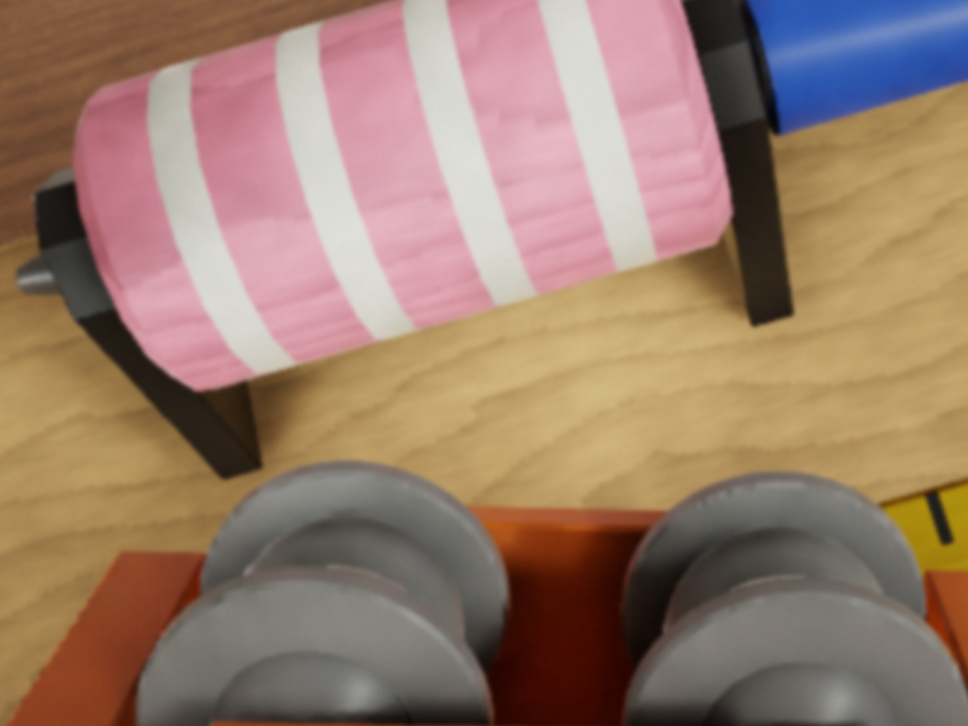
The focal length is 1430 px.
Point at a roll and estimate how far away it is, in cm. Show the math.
Pixel: (582, 165)
Edge pixels: (94, 254), (703, 78)
Size in pixels = sqrt((703 - 94)**2 + (254 - 78)**2) = 634 px
Physical size ~ 5.5 cm
Depth = focal length * physical size / size in pixels = 1430 * 5.5 / 634 = 12.4 cm
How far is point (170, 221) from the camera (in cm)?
12.4
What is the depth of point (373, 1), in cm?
31.2
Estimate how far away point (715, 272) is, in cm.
16.1
